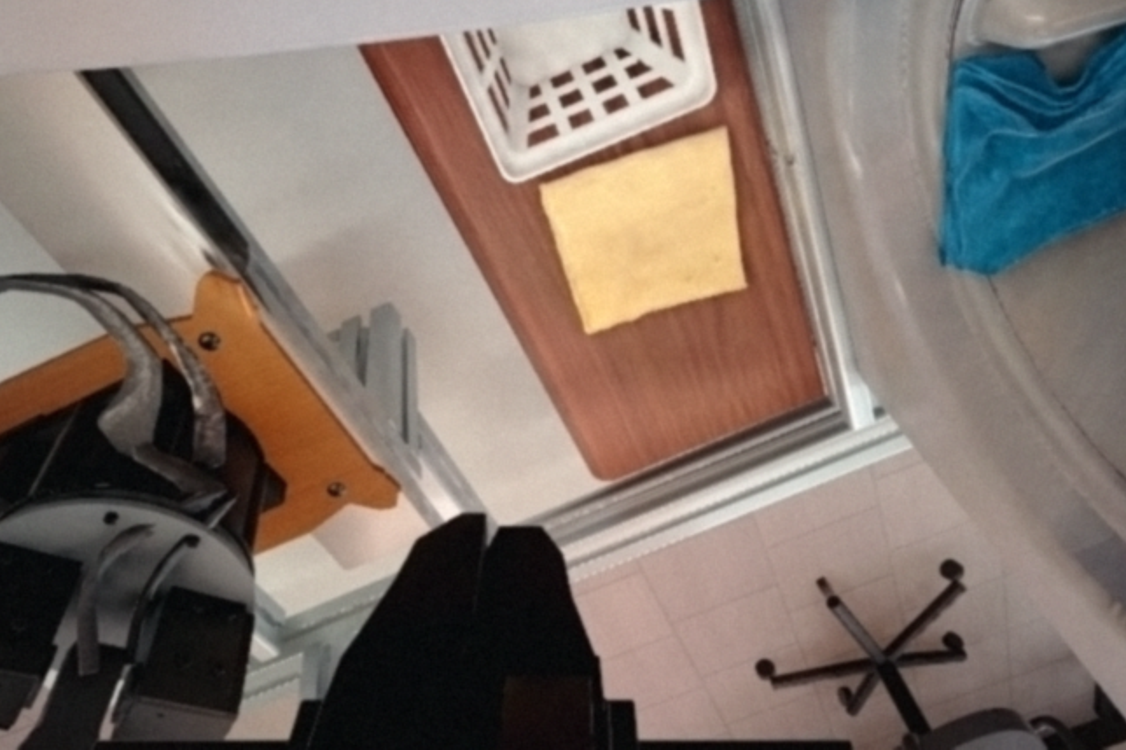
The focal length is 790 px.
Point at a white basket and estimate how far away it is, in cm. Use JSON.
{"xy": [528, 53], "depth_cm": 38.4}
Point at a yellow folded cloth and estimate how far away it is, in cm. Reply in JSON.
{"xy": [633, 268], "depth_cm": 45.6}
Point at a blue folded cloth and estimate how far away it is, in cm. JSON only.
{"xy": [999, 191], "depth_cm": 33.7}
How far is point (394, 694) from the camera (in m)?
0.097
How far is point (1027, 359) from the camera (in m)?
0.346
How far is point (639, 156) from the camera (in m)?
0.417
